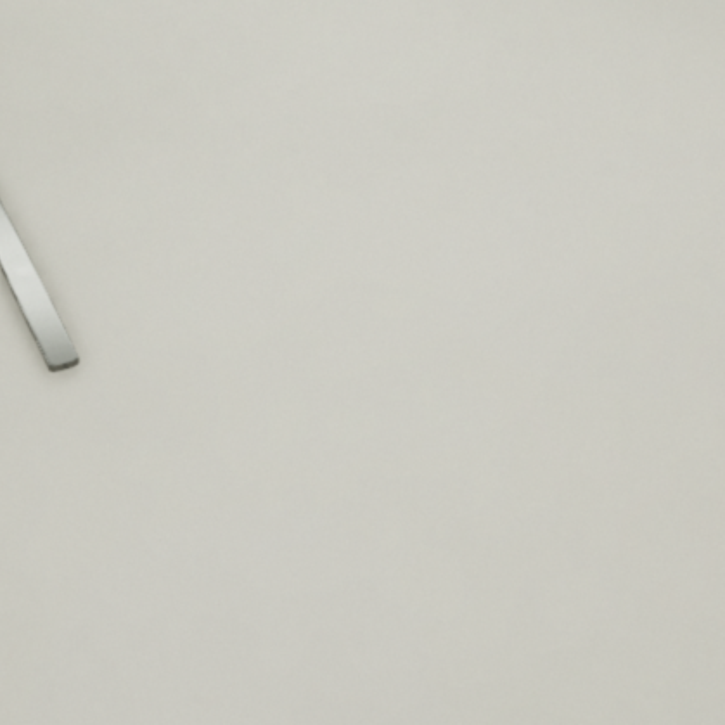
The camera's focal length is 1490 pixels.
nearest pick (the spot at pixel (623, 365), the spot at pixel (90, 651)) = spot at pixel (90, 651)
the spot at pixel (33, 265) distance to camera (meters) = 0.544
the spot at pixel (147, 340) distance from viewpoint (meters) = 0.531
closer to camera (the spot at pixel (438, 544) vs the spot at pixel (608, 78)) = spot at pixel (438, 544)
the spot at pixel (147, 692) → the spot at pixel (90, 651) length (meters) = 0.022
